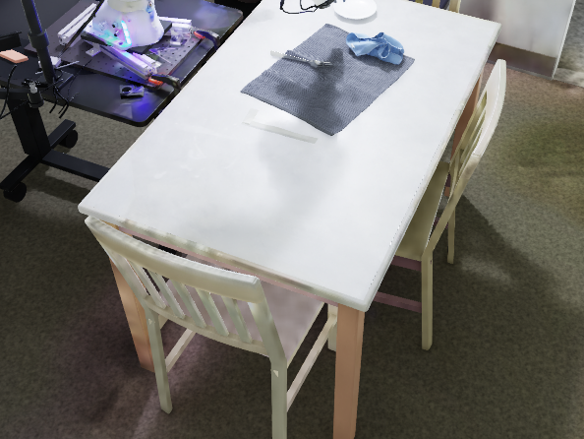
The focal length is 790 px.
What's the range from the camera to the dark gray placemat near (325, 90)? Roughly 2.24 m.
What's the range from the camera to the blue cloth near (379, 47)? Roughly 2.32 m.
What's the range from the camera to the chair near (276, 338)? Roughly 1.86 m.
